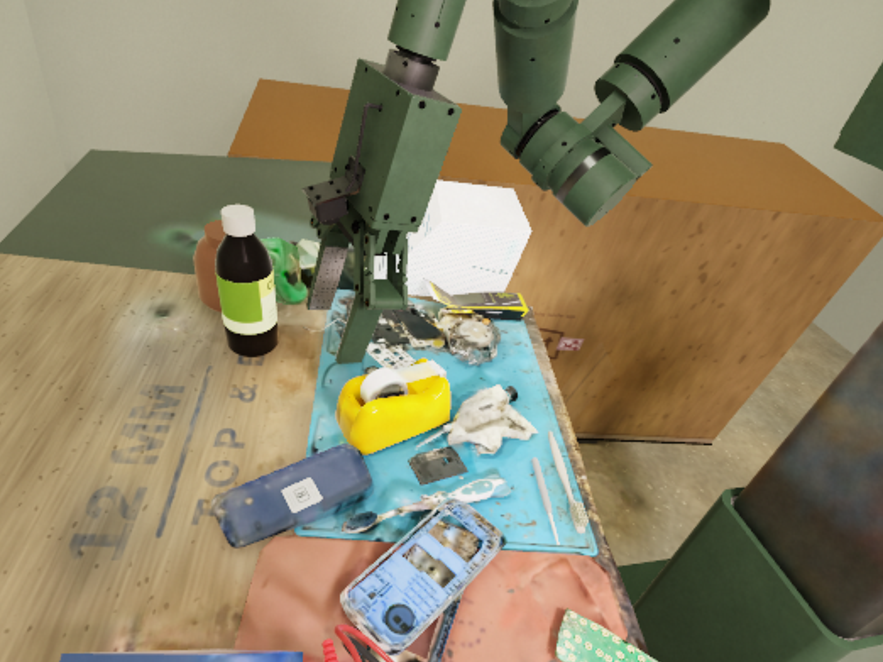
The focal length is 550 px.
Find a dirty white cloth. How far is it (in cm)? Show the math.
Location: (489, 415)
Edge pixels: (473, 396), (497, 448)
Span in the image = sqrt((497 - 473)^2 + (448 - 396)^2) = 57 px
Actual span ≈ 5.8 cm
Depth = focal length * actual span / span in the image = 550 * 5.8 / 57 = 56.0 cm
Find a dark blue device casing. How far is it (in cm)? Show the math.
Location: (337, 479)
Edge pixels: (220, 525), (366, 467)
Span in the image = sqrt((366 - 220)^2 + (525 - 467)^2) = 157 px
Actual span ≈ 12.5 cm
Depth = focal length * actual span / span in the image = 550 * 12.5 / 157 = 43.8 cm
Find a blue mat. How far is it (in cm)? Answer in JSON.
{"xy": [523, 515], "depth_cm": 47.1}
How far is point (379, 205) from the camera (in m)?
0.383
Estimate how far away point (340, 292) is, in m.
0.699
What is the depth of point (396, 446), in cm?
51.2
